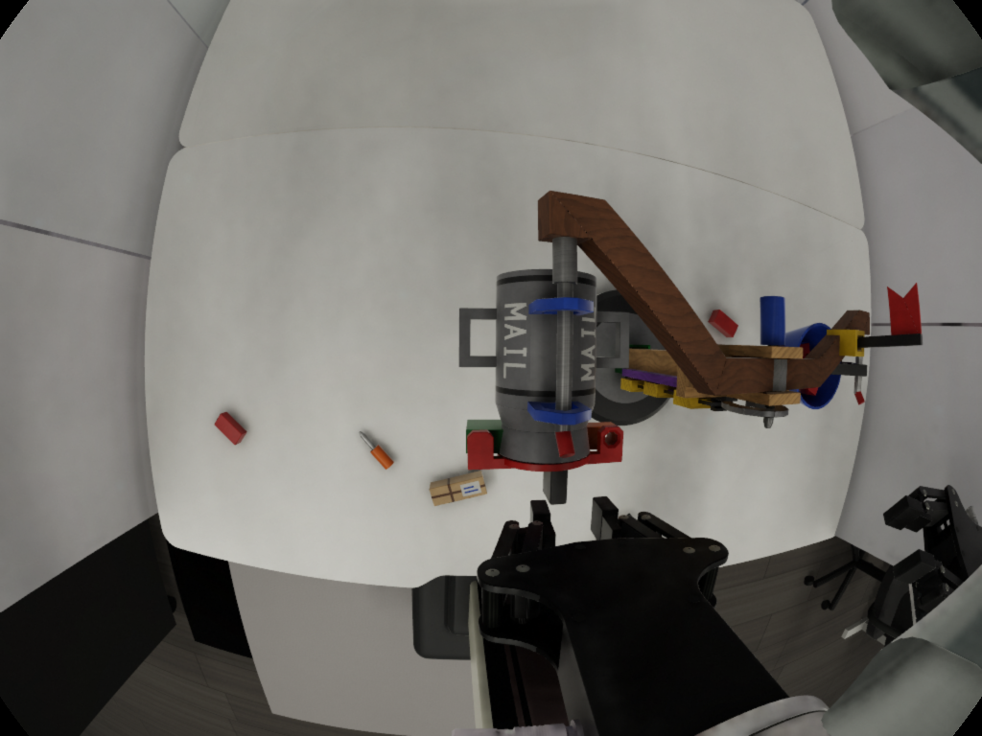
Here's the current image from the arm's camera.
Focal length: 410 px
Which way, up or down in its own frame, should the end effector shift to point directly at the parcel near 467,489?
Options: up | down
down
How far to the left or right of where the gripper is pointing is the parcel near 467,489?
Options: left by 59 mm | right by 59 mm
left by 59 mm
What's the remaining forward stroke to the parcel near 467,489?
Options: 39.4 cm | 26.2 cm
26.2 cm
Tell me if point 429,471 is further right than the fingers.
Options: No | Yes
No
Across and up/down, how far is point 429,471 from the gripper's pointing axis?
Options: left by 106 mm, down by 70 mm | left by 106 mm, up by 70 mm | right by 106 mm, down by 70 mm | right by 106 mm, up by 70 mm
left by 106 mm, down by 70 mm
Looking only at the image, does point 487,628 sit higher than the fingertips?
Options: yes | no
no
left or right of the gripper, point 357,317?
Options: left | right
left
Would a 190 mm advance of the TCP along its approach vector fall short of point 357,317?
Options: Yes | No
Yes
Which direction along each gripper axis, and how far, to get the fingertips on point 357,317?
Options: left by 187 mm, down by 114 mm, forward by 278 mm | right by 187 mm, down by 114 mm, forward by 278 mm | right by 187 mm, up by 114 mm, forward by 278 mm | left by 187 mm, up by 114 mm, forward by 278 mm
left by 187 mm, up by 114 mm, forward by 278 mm
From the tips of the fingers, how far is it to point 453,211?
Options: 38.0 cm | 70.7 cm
38.0 cm
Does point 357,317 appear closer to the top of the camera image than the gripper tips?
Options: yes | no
yes
